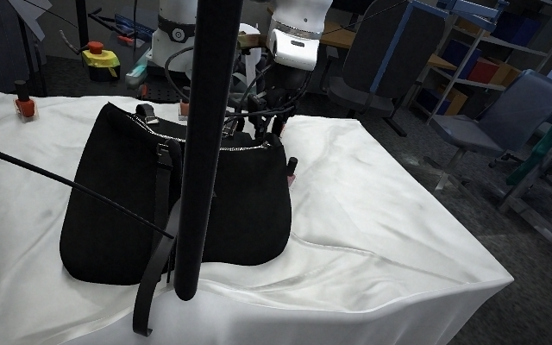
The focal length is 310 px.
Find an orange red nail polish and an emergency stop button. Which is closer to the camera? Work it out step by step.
Orange red nail polish: at (23, 111), depth ≈ 59.5 cm
Emergency stop button: at (101, 65), depth ≈ 93.5 cm
Compare the depths: 59.5 < 93.5
Answer: orange red nail polish
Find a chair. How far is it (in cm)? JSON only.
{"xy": [461, 131], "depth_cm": 211.1}
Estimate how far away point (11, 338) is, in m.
0.326
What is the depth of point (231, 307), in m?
0.395
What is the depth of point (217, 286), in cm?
39.7
